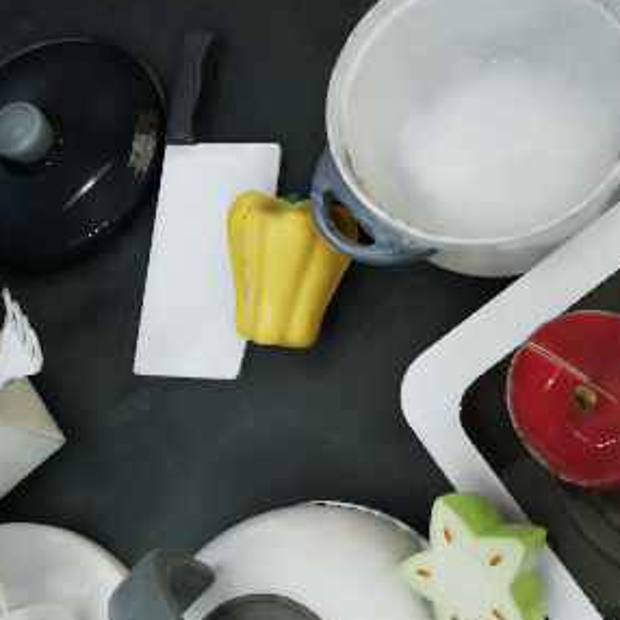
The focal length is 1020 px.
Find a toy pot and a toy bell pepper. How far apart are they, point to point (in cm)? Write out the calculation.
Toy pot: pixel (430, 92), depth ≈ 43.1 cm
Toy bell pepper: pixel (289, 228), depth ≈ 38.0 cm
Difference across the image ≈ 8.2 cm
Depth difference = 43.1 - 38.0 = 5.1 cm
Total distance = sqrt(difference across the image^2 + depth difference^2) = sqrt(8.2^2 + 5.1^2) = 9.7 cm
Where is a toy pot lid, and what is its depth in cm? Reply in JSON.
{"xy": [31, 163], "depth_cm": 46.0}
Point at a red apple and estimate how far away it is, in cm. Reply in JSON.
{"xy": [584, 339], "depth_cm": 29.9}
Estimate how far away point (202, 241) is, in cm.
43.7
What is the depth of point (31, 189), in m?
0.457
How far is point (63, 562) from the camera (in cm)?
40.3
